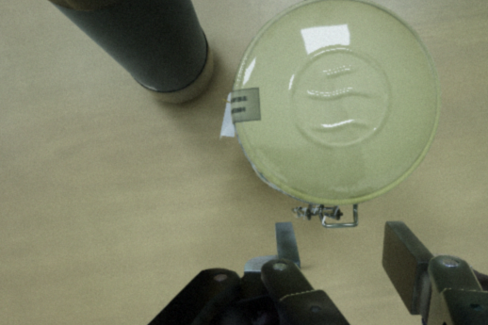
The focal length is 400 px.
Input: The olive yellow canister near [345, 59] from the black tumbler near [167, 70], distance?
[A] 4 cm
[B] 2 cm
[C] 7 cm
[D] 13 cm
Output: [D]
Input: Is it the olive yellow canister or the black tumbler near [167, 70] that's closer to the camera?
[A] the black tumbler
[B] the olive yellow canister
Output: [B]
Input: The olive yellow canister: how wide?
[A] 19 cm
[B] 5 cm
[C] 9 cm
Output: [C]
